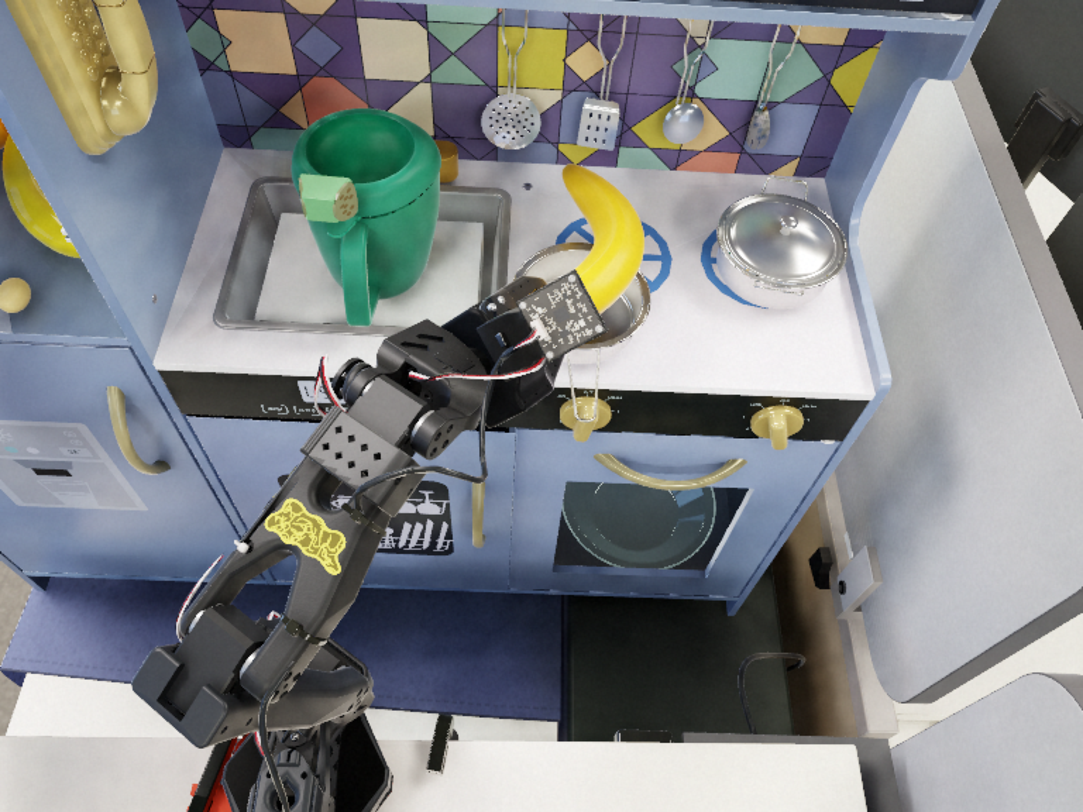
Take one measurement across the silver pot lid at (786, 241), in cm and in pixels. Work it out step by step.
Actual size ~ 9.1 cm
Edges: (723, 225), (841, 255)
Size in pixels = sqrt((841 - 723)**2 + (255 - 225)**2) = 122 px
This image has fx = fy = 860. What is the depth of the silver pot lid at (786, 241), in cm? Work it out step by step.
Distance = focal length * actual size / size in pixels = 860 * 9.1 / 122 = 64.1 cm
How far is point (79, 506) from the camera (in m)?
0.80
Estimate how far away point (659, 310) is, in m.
0.66
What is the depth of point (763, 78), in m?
0.66
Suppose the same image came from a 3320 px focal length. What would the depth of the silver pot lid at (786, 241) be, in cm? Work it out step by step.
Distance = focal length * actual size / size in pixels = 3320 * 9.1 / 122 = 247.6 cm
